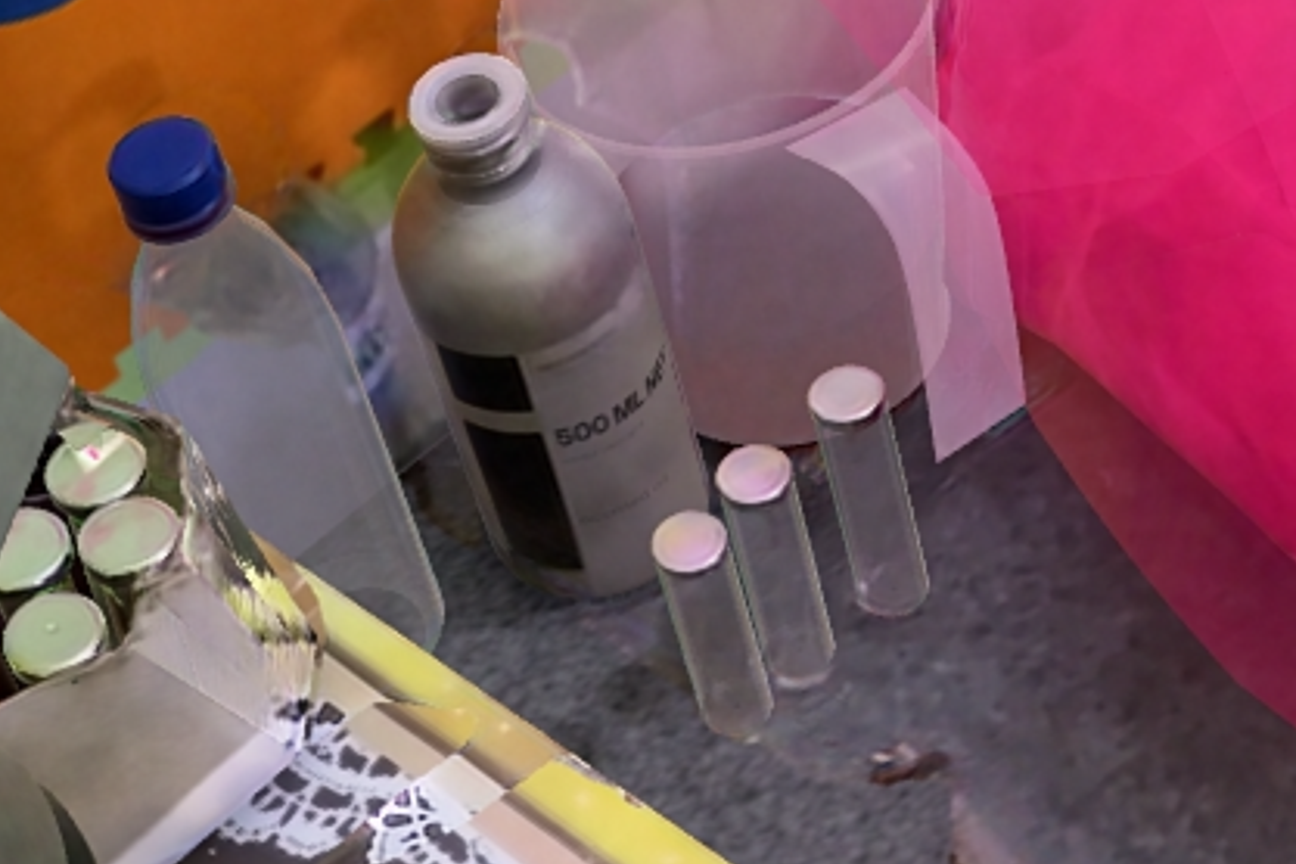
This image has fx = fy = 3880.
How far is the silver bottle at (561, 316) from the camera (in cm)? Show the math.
Actual span ≈ 7.1 cm
Endpoints: (426, 362), (652, 287)
Apparent span = √((652 - 426)² + (362 - 287)²) = 238 px
Distance from the camera = focal length · actual span / apparent span = 3880 · 7.1 / 238 = 115.7 cm
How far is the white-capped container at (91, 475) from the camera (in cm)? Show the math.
Actual span ≈ 2.2 cm
Endpoints: (53, 502), (139, 444)
Apparent span = √((139 - 53)² + (502 - 444)²) = 104 px
Distance from the camera = focal length · actual span / apparent span = 3880 · 2.2 / 104 = 82.1 cm
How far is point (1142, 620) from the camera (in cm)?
116.9
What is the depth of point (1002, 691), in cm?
116.2
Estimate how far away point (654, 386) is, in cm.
117.2
